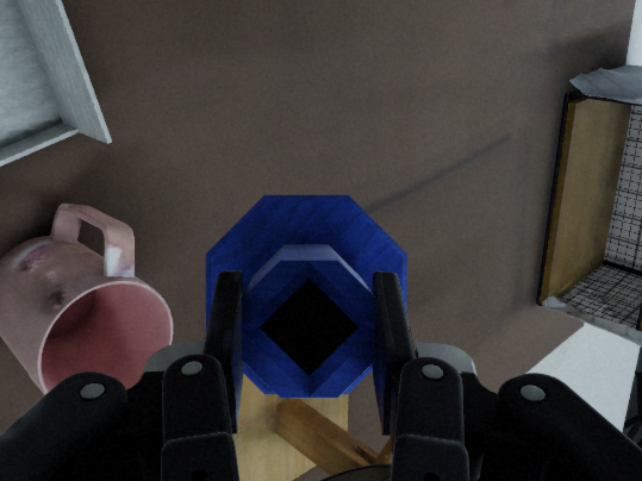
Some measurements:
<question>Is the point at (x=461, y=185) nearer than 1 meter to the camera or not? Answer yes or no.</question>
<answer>yes</answer>
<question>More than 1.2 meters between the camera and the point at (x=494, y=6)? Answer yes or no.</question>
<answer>no</answer>
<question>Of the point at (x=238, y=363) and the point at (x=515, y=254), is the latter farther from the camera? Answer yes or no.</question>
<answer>yes</answer>
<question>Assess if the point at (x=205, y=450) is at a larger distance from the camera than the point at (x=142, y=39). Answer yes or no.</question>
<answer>no</answer>
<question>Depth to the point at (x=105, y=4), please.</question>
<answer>Somewhere near 0.398 meters.</answer>
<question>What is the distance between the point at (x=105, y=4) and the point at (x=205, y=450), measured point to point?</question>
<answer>They're about 0.365 meters apart.</answer>
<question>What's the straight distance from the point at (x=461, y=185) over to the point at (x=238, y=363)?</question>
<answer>Around 0.603 meters.</answer>
